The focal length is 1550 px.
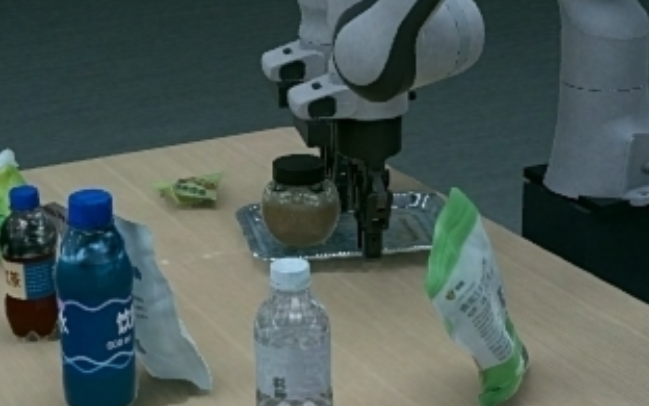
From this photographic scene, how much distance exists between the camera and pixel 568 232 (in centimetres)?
198.2

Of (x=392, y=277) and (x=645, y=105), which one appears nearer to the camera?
(x=392, y=277)

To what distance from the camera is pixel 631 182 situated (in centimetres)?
196.0

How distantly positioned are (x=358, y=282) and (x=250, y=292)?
12.3 centimetres

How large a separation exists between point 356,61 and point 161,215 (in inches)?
19.44

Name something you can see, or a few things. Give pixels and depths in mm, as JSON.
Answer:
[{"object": "clear bottle", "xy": [292, 359], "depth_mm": 1201}, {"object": "small dark bottle", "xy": [21, 248], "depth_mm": 1553}, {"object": "green white pouch", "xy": [466, 267], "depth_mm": 1398}, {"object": "blue bottle", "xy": [88, 350], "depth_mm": 1409}]

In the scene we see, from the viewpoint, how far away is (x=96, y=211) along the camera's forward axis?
4.525ft

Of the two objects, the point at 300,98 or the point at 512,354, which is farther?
the point at 300,98

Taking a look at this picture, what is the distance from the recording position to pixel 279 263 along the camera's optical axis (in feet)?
3.965

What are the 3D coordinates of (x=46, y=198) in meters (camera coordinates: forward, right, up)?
(2.004, -0.359, 0.005)

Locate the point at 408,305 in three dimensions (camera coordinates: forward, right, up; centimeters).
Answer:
(167.4, 9.1, -11.0)

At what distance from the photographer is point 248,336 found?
160.2cm

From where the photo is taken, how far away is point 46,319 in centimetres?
158.5

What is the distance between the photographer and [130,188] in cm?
203.9

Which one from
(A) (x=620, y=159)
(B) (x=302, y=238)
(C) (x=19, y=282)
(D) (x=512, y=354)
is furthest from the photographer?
(A) (x=620, y=159)

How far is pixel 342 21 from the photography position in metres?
1.555

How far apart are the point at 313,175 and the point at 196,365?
38.8 cm

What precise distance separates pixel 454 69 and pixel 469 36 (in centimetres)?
3.8
